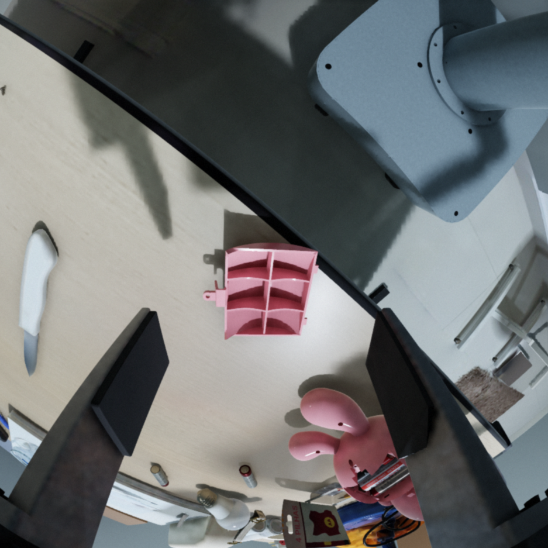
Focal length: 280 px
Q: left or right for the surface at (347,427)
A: right
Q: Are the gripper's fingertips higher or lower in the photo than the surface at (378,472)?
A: higher
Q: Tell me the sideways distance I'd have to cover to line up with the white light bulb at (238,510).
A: left by 1.9 in
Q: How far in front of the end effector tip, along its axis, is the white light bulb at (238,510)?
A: 2.0 in
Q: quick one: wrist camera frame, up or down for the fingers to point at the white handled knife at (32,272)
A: up
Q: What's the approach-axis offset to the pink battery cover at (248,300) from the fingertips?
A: 2.2 in
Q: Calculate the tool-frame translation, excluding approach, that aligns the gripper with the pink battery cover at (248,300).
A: left by 0.5 in / down by 0.4 in
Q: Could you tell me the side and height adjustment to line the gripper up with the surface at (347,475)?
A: right by 2.5 in / down by 5.9 in
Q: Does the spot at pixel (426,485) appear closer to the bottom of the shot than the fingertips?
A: yes
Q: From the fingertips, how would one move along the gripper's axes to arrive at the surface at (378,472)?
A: right by 3.6 in / down by 6.2 in / forward by 0.4 in
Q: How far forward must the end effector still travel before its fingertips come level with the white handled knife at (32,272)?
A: 1.8 in
